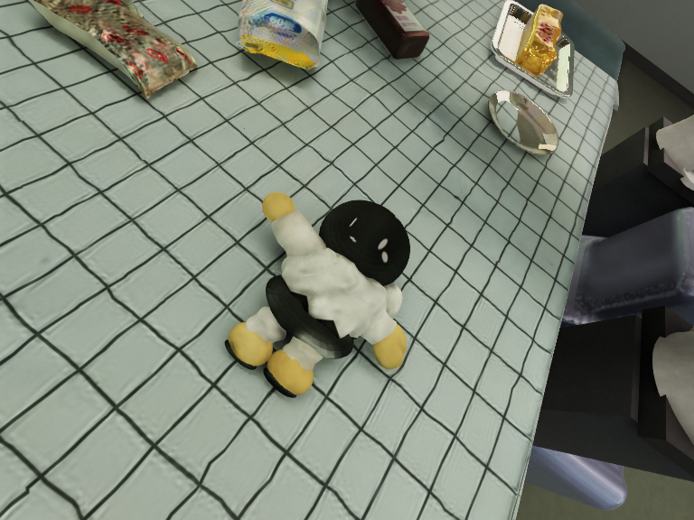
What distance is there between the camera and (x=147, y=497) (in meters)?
0.183

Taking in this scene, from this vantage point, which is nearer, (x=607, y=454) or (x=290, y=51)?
(x=290, y=51)

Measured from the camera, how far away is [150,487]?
0.185m

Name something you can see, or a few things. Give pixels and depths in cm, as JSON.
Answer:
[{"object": "tray", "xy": [506, 46], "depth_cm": 56.5}, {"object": "gold snack package", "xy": [544, 16], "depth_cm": 55.8}, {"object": "plush doll", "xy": [350, 292], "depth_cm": 20.1}, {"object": "plate", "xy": [535, 120], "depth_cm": 48.6}, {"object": "dark brown bottle", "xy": [391, 21], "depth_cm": 41.6}]

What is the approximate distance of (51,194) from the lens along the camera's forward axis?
0.233 m

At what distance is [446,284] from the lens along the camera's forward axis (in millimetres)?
310

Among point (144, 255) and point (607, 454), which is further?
point (607, 454)

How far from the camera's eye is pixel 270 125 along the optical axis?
1.066 ft

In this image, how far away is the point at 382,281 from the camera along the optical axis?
0.761 feet

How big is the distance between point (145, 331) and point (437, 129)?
0.414 meters

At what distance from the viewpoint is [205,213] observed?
26.5 centimetres

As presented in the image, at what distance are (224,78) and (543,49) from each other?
0.558 meters

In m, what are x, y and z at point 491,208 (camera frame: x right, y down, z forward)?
(0.188, -0.068, 0.377)

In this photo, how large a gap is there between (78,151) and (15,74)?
9.9cm

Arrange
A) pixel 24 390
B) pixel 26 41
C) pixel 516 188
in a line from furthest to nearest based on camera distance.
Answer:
pixel 516 188 → pixel 26 41 → pixel 24 390

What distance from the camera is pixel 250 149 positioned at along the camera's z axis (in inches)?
11.97

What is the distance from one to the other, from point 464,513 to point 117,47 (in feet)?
1.639

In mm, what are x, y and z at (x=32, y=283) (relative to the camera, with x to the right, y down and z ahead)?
(-226, 17, 208)
